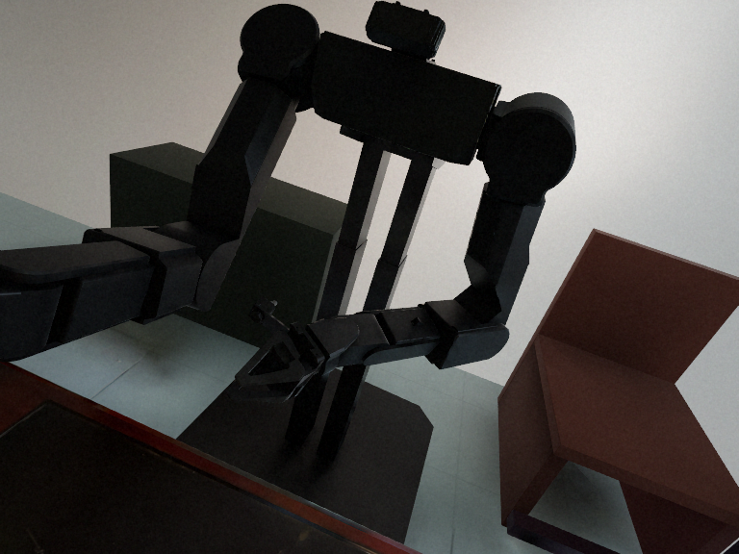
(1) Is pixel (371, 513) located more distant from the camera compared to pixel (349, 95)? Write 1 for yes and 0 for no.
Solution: 1
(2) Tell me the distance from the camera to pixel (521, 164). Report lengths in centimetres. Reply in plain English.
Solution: That's 58.4 centimeters.
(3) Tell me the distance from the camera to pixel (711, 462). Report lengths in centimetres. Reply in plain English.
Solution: 127.9 centimeters from the camera.
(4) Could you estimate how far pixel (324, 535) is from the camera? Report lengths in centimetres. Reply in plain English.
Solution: Approximately 43.0 centimeters.
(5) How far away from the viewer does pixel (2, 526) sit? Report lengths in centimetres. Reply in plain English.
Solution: 36.4 centimeters, roughly.
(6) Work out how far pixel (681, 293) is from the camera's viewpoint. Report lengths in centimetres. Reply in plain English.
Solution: Maybe 149.2 centimeters.
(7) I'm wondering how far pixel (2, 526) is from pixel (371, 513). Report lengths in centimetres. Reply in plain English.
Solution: Roughly 81.5 centimeters.
